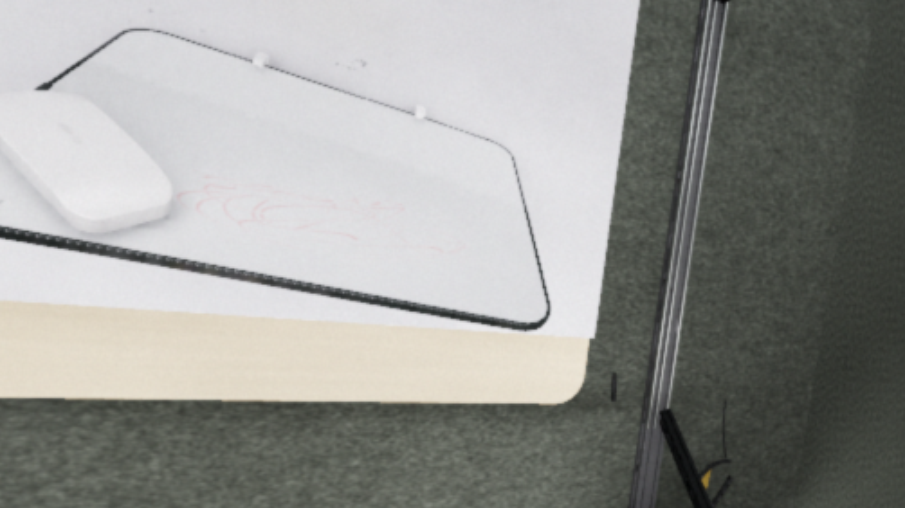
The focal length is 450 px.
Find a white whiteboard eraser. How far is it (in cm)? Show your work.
Position in the image: (74, 152)
Opposite edges: (11, 92), (143, 223)
Span in the image = √((143 − 11)² + (223 − 92)²) = 186 px
Real span ≈ 11.9 cm
Distance = focal length × real span ÷ span in the image = 450 × 11.9 ÷ 186 = 28.8 cm
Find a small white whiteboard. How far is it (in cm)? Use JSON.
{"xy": [278, 136], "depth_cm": 40.1}
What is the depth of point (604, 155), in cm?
63.5
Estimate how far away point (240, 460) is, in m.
1.151
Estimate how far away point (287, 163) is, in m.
0.380
